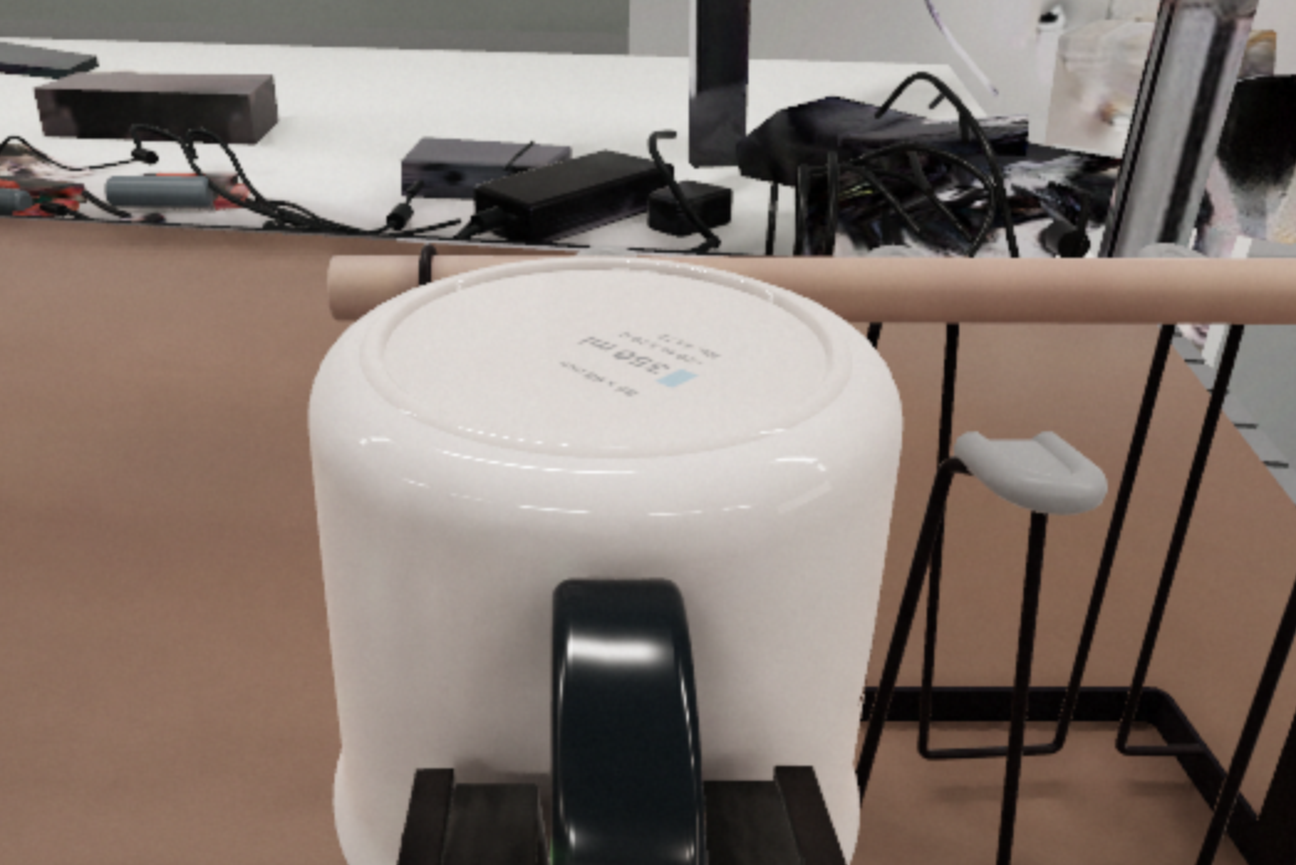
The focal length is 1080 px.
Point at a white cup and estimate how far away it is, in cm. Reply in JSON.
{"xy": [521, 610], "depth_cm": 13.1}
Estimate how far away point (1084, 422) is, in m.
0.546
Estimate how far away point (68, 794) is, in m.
0.331
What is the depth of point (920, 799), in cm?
32.8
